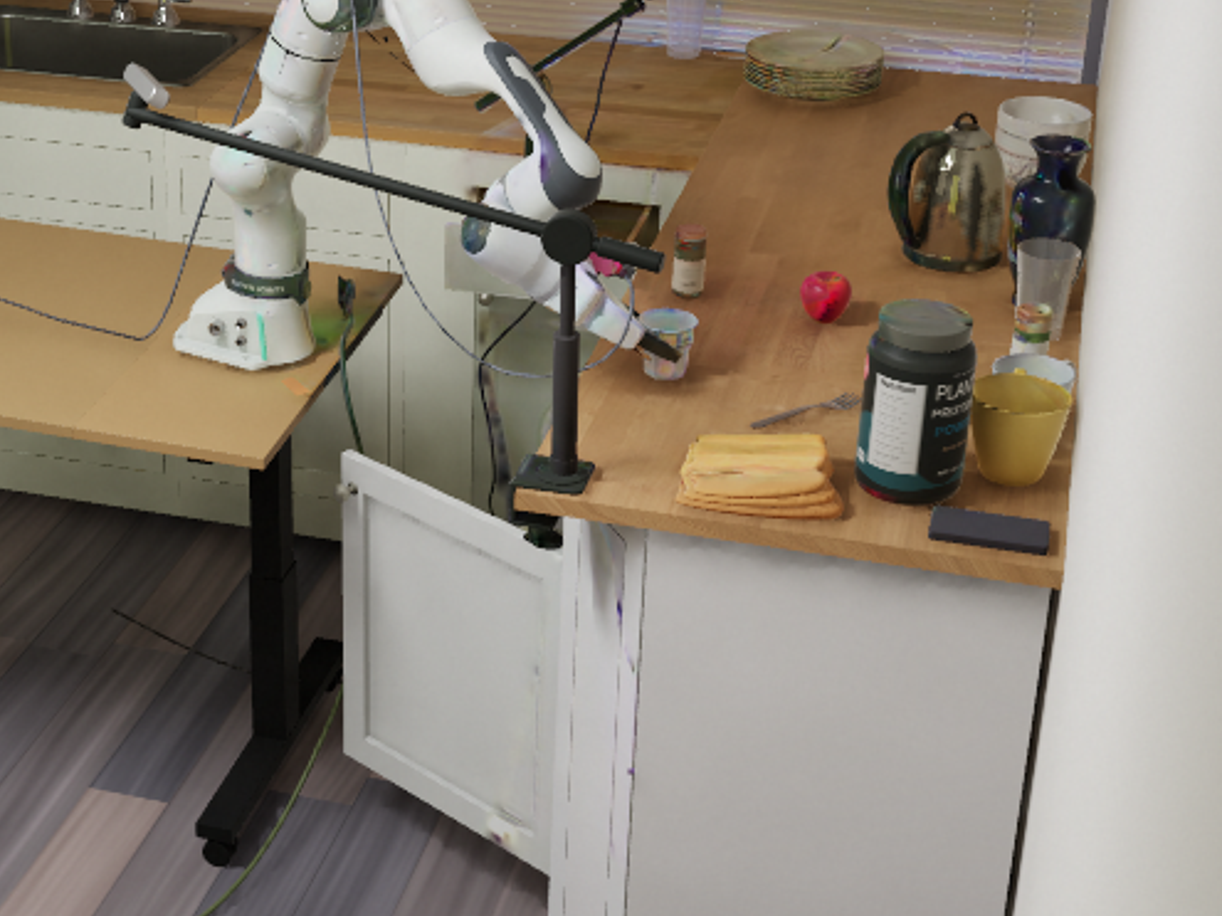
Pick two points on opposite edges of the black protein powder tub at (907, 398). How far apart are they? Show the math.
True size: about 13.4 cm
Edge pixels: (859, 413), (970, 425)
Size in the image = sqrt((970 - 859)^2 + (425 - 413)^2) = 112 px
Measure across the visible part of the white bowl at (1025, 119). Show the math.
True size: about 16.6 cm
Edge pixels: (997, 117), (1091, 117)
Size in the image = 1091 - 997 = 94 px
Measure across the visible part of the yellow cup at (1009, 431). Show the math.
True size: about 15.0 cm
Edge pixels: (993, 481), (1028, 375)
Size in the image = sqrt((1028 - 993)^2 + (481 - 375)^2) = 112 px
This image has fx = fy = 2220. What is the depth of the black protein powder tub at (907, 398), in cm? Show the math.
Distance = focal length * true size / size in the image = 2220 * 13.4 / 112 = 265.6 cm
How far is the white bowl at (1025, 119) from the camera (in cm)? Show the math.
Distance = focal length * true size / size in the image = 2220 * 16.6 / 94 = 392.0 cm
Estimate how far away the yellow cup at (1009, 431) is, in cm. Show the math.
Distance = focal length * true size / size in the image = 2220 * 15.0 / 112 = 297.3 cm
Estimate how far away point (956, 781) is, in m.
2.796
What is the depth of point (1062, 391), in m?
2.818
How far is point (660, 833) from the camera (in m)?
2.966
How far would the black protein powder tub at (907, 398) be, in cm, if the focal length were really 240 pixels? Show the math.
Distance = focal length * true size / size in the image = 240 * 13.4 / 112 = 28.7 cm
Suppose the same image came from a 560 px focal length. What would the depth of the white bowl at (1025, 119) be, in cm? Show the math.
Distance = focal length * true size / size in the image = 560 * 16.6 / 94 = 98.9 cm
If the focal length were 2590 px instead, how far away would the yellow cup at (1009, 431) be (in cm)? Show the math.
Distance = focal length * true size / size in the image = 2590 * 15.0 / 112 = 346.9 cm
